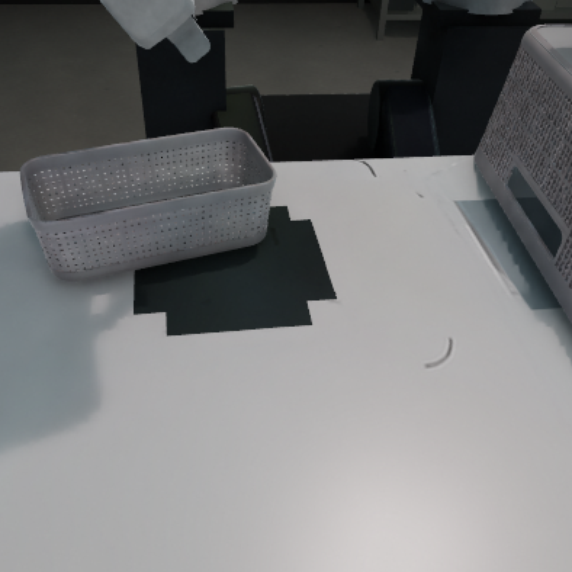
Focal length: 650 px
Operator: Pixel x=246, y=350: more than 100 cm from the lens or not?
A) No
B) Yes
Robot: A) No
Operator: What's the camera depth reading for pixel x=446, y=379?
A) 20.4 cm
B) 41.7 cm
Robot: B) 41.7 cm
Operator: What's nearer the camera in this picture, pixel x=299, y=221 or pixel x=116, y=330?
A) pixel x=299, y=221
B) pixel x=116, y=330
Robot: B) pixel x=116, y=330
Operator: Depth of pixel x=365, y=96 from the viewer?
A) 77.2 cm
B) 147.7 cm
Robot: B) 147.7 cm
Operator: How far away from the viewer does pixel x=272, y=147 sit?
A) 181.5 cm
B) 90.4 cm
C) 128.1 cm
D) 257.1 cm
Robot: C) 128.1 cm
